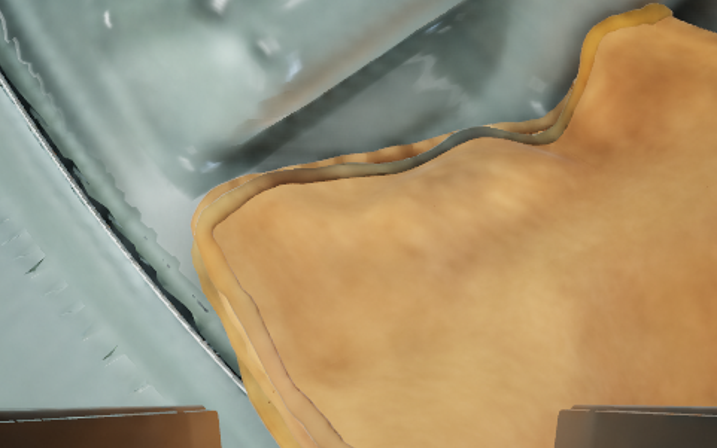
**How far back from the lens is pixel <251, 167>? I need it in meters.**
0.18 m

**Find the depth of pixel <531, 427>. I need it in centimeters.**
15 cm

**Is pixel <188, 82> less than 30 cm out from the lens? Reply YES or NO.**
YES

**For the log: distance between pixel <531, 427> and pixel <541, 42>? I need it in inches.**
3 in

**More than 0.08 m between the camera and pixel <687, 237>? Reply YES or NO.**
YES

